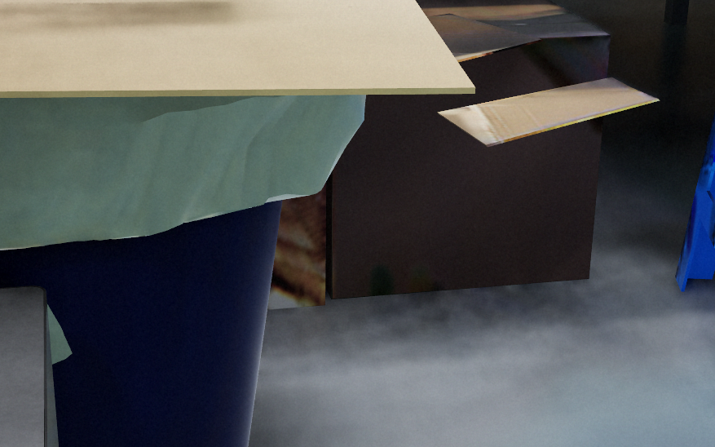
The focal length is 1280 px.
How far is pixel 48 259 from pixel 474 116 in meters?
0.570

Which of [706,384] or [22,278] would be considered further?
[706,384]

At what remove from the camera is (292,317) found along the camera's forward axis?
154.0 centimetres

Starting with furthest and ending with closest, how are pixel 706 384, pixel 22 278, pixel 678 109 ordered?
pixel 678 109
pixel 706 384
pixel 22 278

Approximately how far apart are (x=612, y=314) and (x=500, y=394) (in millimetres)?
256

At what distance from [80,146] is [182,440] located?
0.317 meters

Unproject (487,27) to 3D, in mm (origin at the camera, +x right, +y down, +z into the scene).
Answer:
(156, -235, 1539)

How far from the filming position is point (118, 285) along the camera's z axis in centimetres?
98.3

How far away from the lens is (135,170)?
35.66 inches

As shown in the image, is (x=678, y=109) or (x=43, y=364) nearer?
(x=43, y=364)

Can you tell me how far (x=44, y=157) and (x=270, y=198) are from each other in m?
0.211

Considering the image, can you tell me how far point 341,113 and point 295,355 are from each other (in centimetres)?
48.8

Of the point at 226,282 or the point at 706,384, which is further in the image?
the point at 706,384

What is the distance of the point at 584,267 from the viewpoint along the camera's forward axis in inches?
65.06

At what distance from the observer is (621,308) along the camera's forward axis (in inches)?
62.16

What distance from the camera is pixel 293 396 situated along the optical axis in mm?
1364

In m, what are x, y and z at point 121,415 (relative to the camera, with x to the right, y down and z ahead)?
(-0.191, 0.155, 1.035)

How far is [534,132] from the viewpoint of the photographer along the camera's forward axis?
4.311 feet

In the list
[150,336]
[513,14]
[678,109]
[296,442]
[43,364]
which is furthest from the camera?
[678,109]

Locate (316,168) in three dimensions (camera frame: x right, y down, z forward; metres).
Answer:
(-0.033, -0.044, 1.031)

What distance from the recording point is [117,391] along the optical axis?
102.4 cm

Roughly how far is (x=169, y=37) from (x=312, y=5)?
5.93 inches

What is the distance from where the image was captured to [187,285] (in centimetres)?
101.7
